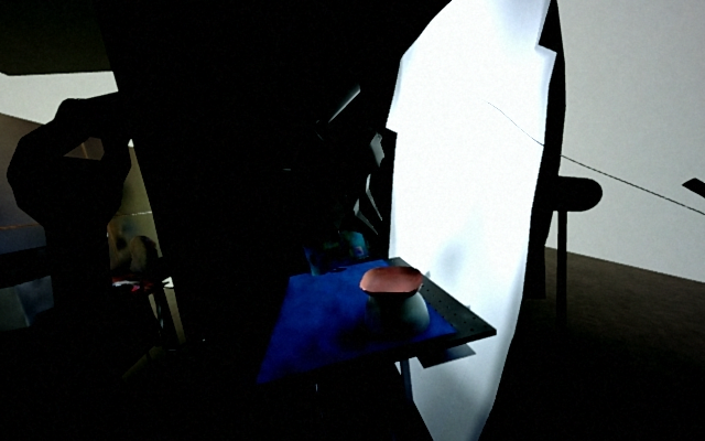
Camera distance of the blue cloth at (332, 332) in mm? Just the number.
465

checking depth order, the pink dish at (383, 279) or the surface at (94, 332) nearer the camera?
surface at (94, 332)

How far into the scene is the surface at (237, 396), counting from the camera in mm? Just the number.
346

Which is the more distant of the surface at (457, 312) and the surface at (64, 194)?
surface at (457, 312)

